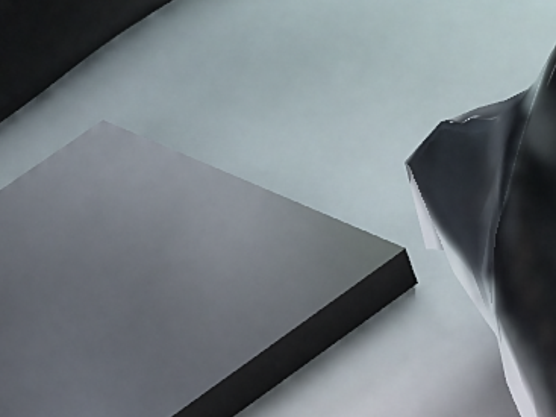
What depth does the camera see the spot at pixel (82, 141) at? Roughly 80.1 centimeters.
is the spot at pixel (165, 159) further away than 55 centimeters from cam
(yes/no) yes
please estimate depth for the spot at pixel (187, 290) Depth: 75.7 centimeters.
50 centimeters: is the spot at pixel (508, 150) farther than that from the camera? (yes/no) yes
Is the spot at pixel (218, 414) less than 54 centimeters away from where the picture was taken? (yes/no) no
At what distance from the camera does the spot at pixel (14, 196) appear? About 79.4 centimeters.
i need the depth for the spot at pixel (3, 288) The camera is 77.3 centimeters from the spot at pixel (3, 288).
